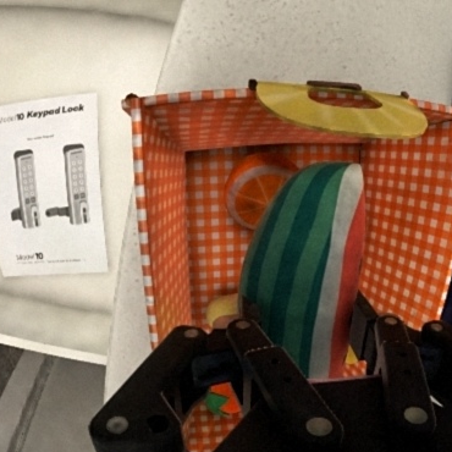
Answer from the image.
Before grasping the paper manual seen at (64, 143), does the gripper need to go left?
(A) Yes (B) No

A

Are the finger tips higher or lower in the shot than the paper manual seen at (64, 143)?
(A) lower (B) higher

A

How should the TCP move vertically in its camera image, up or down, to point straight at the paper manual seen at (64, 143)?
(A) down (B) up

B

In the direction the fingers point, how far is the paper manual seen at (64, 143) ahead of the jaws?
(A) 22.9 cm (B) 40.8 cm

A

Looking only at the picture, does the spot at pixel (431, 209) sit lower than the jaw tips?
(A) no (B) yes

A

